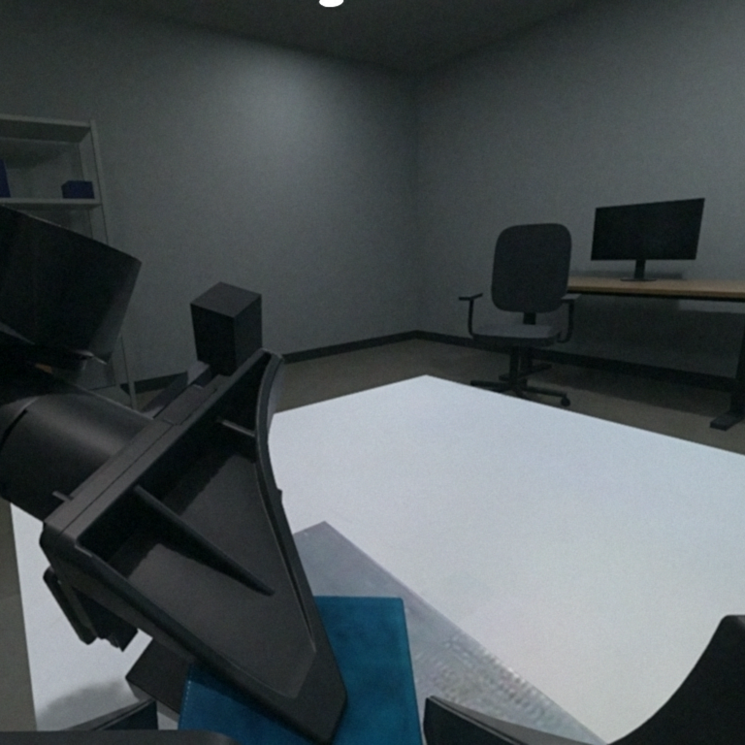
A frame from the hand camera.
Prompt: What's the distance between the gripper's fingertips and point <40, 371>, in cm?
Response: about 17.7 centimetres

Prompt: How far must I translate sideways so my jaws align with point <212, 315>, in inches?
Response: 1.5 inches to the left

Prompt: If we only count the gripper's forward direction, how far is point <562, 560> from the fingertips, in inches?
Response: about 9.8 inches

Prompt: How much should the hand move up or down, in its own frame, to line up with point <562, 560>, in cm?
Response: 13.9 centimetres down

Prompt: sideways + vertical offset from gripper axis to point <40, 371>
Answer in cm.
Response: 11.7 centimetres to the left; 7.0 centimetres up

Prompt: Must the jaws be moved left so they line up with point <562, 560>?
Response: nope

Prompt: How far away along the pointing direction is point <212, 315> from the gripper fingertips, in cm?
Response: about 12.3 centimetres

